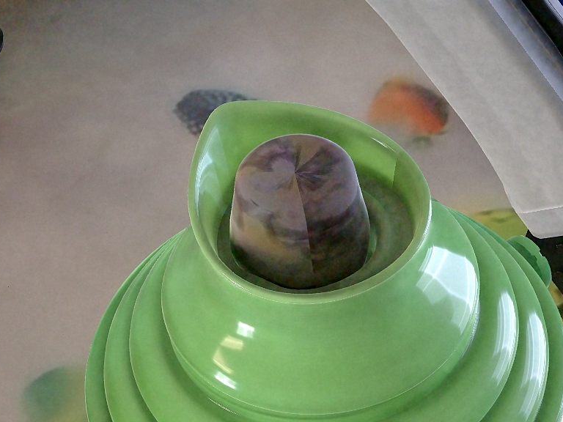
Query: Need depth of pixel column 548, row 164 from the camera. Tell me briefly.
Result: 1.184 metres, roughly.
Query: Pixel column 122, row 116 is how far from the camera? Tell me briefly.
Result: Close to 1.410 metres.
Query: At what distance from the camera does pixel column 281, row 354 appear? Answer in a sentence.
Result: The camera is 0.858 metres from pixel column 281, row 354.
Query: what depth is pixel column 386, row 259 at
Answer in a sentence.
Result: Its depth is about 0.866 metres.
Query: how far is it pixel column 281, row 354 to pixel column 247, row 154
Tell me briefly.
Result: Just about 0.069 metres.
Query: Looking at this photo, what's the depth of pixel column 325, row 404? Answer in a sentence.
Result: The camera is 0.858 metres from pixel column 325, row 404.
